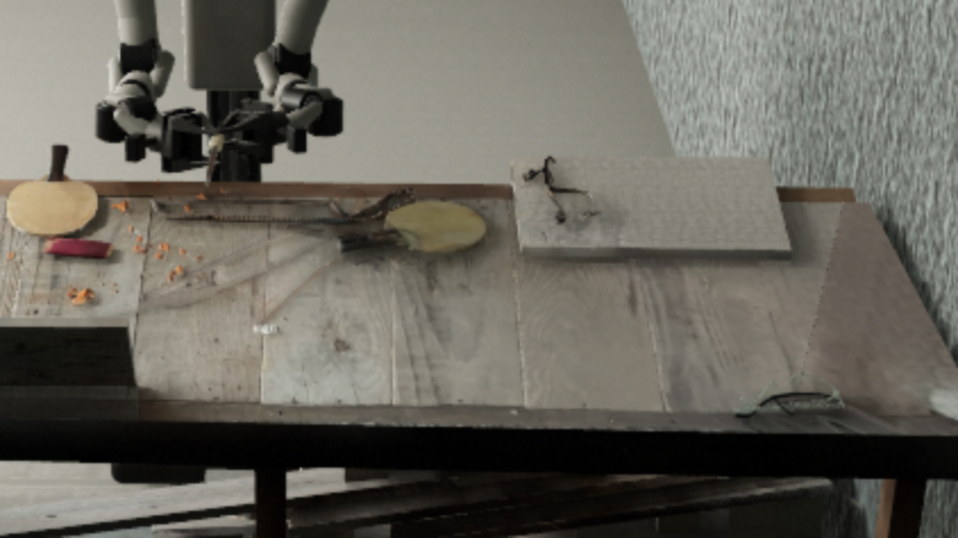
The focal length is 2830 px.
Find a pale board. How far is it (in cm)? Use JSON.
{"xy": [679, 205], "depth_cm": 472.8}
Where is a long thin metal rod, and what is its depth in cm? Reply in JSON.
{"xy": [175, 216], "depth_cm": 474.7}
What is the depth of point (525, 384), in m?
4.355
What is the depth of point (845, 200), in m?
4.769
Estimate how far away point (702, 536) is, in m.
5.485
